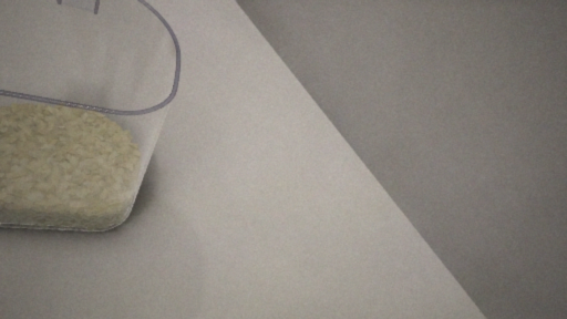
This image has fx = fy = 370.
Input: If I drew a straight line from pixel (247, 16) to pixel (37, 285), how long would it be in cm? No need to be exact.
Output: about 25 cm
Input: Has pixel (37, 285) got more than 26 cm of space between it and the camera? Answer yes or no.
Output: no
Input: Depth-wise, which is further back, pixel (291, 205) or pixel (247, 16)?
Output: pixel (247, 16)
